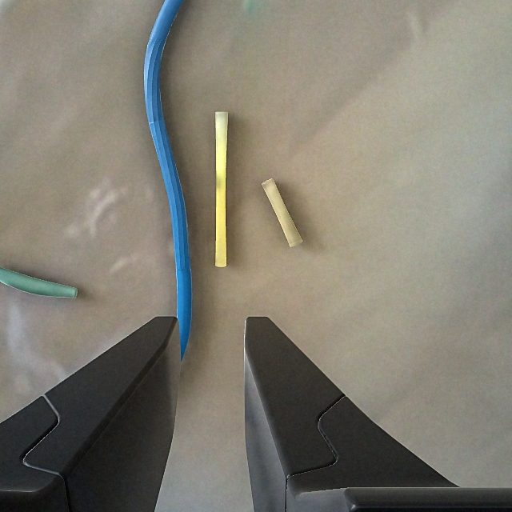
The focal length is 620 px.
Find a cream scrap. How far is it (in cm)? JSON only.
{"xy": [269, 187], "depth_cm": 14.3}
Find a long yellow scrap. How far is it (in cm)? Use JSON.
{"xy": [220, 230], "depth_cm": 14.5}
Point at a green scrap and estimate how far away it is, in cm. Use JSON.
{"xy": [45, 286], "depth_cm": 14.9}
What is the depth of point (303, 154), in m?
0.144
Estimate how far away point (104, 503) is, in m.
0.071
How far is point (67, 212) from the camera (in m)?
0.149
